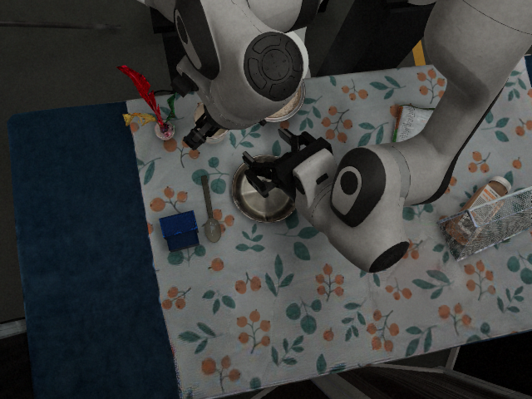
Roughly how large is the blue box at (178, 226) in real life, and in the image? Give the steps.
True size: about 6.5 cm
Edge pixels: (176, 214), (184, 249)
Size in the image = sqrt((184 - 176)^2 + (249 - 214)^2) = 36 px
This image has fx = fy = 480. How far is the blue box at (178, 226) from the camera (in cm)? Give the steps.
Distance = focal length * true size / size in the image = 480 * 6.5 / 36 = 86.7 cm
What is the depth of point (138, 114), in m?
0.791
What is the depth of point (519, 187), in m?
1.016
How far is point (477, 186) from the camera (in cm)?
100.6
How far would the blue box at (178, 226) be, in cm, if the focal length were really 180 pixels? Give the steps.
Distance = focal length * true size / size in the image = 180 * 6.5 / 36 = 32.5 cm
